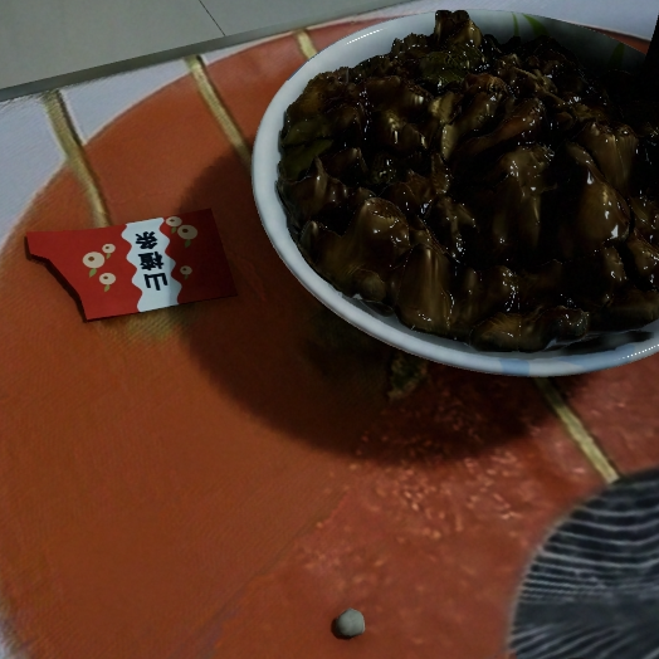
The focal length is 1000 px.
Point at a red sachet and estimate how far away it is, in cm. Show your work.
Location: (154, 252)
Endpoints: (60, 276), (225, 255)
Span in the image = √((225 - 60)² + (276 - 255)²) = 166 px
Actual span ≈ 6.8 cm
Depth = focal length × actual span / span in the image = 1000 × 6.8 / 166 = 41.0 cm
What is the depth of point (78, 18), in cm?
139.2
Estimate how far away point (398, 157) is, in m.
0.371
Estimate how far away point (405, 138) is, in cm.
36.8
